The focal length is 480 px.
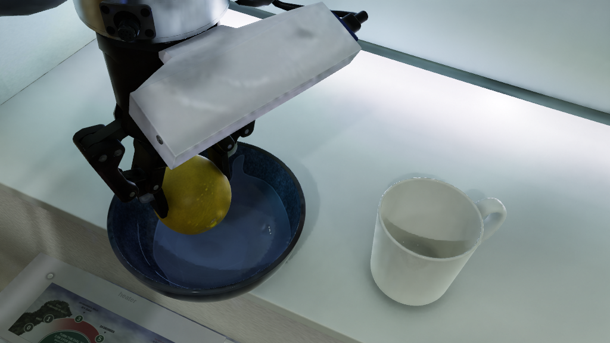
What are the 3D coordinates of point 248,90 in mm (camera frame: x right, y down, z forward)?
(-28, -41, 242)

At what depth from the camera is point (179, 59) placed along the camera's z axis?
0.793 feet

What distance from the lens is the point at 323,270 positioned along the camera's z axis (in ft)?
1.62

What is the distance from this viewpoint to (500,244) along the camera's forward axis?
527 millimetres

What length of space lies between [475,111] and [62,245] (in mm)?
593

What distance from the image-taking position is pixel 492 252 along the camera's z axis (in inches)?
20.44

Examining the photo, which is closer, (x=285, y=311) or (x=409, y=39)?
(x=285, y=311)

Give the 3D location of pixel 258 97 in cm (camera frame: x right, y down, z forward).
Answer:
(-2.3, -3.7, 24.2)

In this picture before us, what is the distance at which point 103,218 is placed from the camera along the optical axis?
0.53 m

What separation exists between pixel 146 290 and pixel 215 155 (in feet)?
1.00

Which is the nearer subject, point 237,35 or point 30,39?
point 237,35

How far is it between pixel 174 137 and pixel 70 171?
1.357 ft

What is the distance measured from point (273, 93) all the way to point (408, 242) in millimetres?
314

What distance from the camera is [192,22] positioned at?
0.838ft

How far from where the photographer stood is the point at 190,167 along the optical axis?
0.40 metres

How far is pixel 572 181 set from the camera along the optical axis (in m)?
0.60

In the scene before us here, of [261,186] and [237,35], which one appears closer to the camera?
[237,35]
